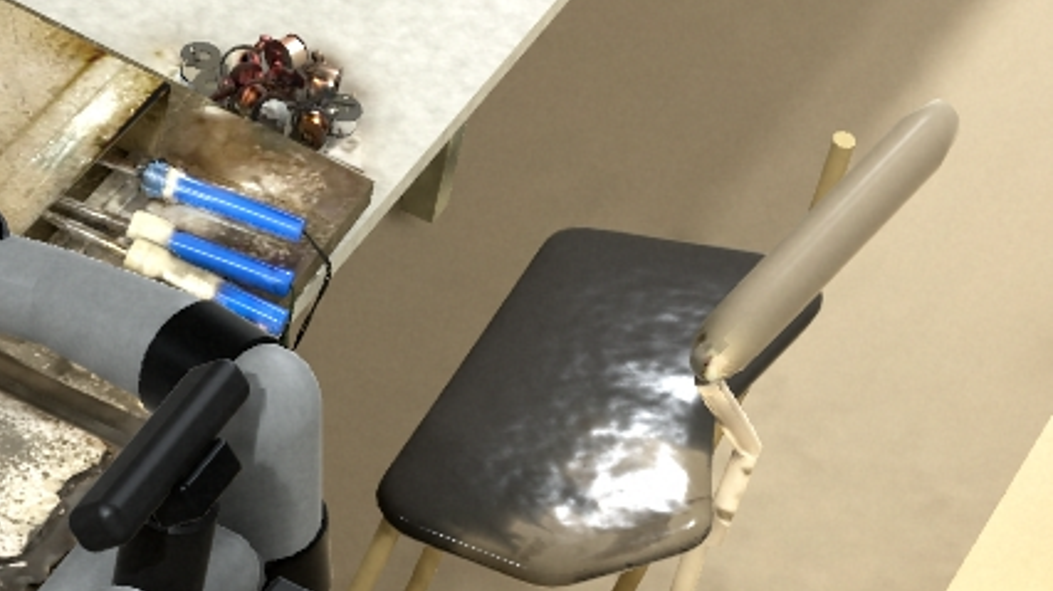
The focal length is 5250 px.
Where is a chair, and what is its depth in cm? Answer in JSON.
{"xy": [530, 416], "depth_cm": 453.0}
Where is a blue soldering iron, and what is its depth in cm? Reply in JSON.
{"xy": [196, 196], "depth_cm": 422.0}
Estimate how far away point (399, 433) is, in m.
5.375
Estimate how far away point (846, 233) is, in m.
4.404
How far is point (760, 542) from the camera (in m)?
5.338
